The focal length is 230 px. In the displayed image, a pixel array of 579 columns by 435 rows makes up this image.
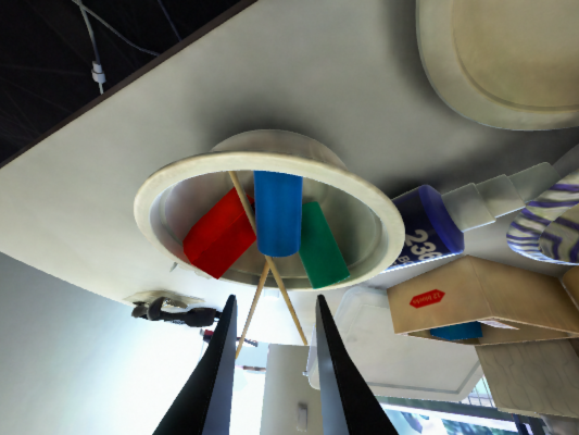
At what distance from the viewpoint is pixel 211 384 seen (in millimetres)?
77

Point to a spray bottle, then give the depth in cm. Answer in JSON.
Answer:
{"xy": [437, 230], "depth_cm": 14.0}

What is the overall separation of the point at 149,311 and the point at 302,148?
18.94 inches

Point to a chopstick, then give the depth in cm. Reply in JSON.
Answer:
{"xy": [271, 264], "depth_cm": 17.4}

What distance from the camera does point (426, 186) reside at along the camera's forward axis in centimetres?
15.6

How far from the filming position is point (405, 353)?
1.311 ft

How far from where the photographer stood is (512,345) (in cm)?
30.8

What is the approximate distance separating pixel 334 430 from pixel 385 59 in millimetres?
156

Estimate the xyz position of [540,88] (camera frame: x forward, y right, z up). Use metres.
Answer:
(0.106, 0.109, 0.057)

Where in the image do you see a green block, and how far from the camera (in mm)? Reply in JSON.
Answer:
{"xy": [326, 260], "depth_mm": 155}

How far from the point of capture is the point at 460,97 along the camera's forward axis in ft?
0.338

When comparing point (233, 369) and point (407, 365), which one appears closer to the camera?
point (233, 369)

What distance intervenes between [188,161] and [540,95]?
6.05 inches

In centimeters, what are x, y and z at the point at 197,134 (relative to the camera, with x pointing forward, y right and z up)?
(14.2, -6.1, 5.4)

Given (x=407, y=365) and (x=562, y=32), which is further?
(x=407, y=365)

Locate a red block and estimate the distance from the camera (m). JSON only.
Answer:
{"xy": [233, 226], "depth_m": 0.150}

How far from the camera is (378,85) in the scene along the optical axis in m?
0.115

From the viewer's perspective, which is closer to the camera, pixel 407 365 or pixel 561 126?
pixel 561 126

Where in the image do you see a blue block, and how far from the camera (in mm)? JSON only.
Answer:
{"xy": [269, 203], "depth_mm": 127}

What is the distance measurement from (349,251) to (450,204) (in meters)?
0.069

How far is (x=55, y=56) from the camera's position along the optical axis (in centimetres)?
76.9

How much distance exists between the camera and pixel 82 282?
1.453ft
